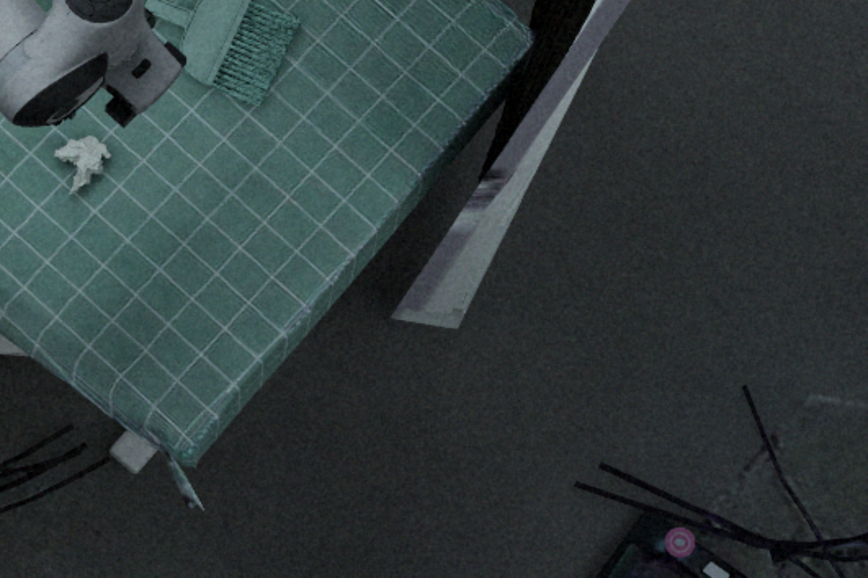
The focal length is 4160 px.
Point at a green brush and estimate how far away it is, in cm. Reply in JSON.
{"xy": [228, 5], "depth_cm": 456.3}
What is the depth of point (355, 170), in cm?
452.8
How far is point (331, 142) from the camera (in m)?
4.534
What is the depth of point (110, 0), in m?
3.902
